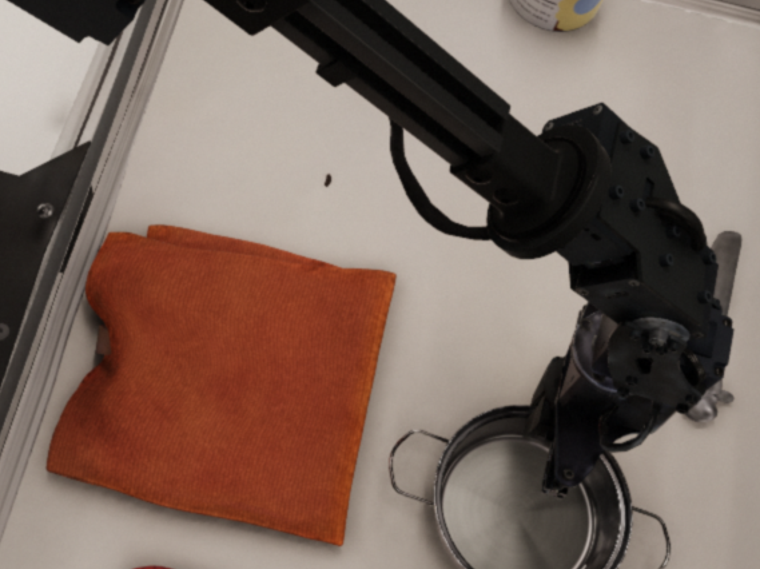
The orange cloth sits 569 mm from the camera.
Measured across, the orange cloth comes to 147 mm.
